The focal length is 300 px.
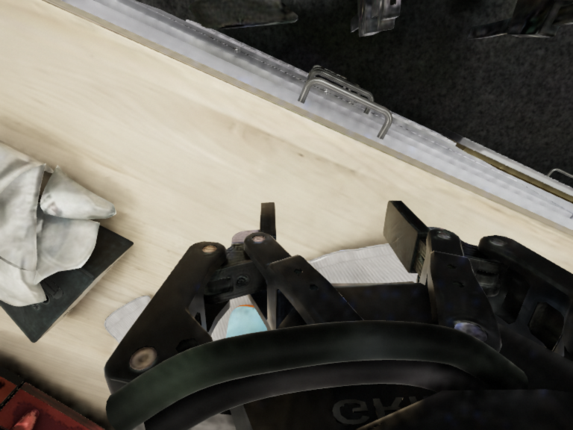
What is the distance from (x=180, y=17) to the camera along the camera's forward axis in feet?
3.156

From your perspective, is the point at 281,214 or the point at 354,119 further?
the point at 354,119

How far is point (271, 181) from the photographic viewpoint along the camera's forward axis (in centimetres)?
26.4

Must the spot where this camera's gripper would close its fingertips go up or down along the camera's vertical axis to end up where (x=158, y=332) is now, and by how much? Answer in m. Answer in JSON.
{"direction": "down", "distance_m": 0.030}

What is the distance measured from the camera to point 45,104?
250 millimetres

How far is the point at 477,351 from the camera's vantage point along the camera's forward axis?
4.2cm

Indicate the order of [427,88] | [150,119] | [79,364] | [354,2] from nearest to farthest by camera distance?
[150,119], [79,364], [354,2], [427,88]

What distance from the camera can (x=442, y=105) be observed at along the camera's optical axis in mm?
1021

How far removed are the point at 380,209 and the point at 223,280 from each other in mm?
188

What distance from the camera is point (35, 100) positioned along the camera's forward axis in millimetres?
250

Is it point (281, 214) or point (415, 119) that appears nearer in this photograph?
point (281, 214)

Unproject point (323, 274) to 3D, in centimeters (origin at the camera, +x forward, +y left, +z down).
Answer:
(29.3, -3.6, 5.7)

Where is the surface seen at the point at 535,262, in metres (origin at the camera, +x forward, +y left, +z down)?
(0.105, -0.086, 0.016)

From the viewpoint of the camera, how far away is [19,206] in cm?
24.4

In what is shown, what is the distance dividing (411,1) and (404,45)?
4.48 inches

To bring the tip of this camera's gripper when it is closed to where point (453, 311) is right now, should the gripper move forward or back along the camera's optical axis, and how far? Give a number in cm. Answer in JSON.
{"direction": "back", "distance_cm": 9.3}

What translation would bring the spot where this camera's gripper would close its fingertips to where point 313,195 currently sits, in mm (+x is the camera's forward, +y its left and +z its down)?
(97, -1, -16)

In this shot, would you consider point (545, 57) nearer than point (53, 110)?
No

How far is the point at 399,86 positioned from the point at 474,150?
329mm

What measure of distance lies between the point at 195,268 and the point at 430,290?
73 millimetres

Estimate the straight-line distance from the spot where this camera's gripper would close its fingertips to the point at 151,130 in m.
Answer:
0.173

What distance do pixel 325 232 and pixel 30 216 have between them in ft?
0.807

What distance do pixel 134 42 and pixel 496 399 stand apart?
277mm

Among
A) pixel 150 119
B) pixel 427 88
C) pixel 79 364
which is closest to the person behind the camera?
pixel 150 119

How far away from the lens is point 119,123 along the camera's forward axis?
25.3 centimetres

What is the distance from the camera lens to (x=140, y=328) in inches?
3.00

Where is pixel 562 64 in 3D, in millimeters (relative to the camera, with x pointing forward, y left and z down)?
(943, -856, -465)
